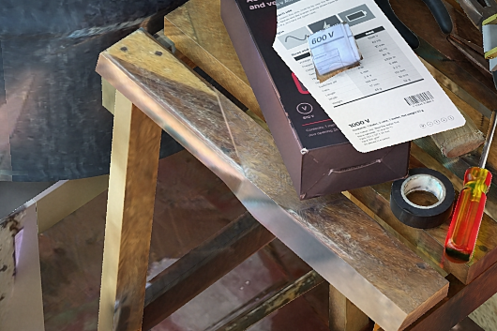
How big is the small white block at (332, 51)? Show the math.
Real span ≈ 4.1 cm
Edges: (323, 29), (341, 72)
Span in the image = √((341 − 323)² + (72 − 29)²) = 47 px
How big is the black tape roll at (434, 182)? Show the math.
Real span ≈ 5.6 cm
Edges: (390, 198), (454, 198)
Span in the image = 454 − 390 = 64 px
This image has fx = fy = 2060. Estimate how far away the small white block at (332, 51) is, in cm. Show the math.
Depth = focal length × real span / span in the image = 2060 × 4.1 / 47 = 179.7 cm
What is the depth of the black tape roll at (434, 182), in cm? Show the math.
Depth = focal length × real span / span in the image = 2060 × 5.6 / 64 = 180.2 cm
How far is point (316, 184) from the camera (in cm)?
177.2
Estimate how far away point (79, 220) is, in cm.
276.0
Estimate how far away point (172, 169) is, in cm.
282.7
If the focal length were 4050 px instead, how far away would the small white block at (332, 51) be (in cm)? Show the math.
Depth = focal length × real span / span in the image = 4050 × 4.1 / 47 = 353.3 cm
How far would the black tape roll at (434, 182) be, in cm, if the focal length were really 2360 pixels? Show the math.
Depth = focal length × real span / span in the image = 2360 × 5.6 / 64 = 206.5 cm
